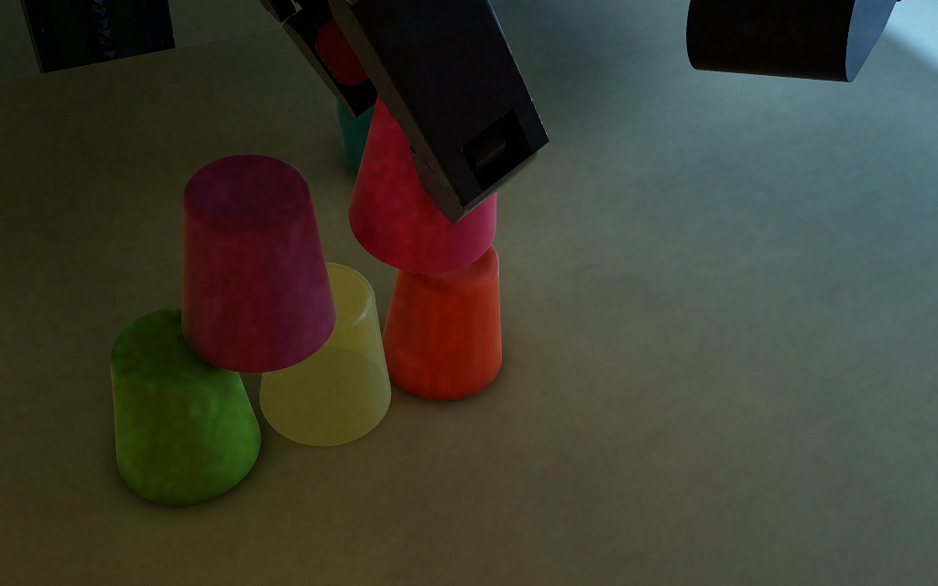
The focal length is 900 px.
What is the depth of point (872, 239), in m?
0.68
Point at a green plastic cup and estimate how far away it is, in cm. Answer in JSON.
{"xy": [179, 398], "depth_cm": 42.5}
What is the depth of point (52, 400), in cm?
50.9
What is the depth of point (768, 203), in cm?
70.0
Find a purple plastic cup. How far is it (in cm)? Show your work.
Pixel: (234, 259)
Endpoints: (258, 153), (258, 372)
Span in pixels = 372 - 153 = 219 px
Actual span ≈ 10.2 cm
Distance from the camera = focal length · actual span / span in pixels = 900 · 10.2 / 219 = 41.9 cm
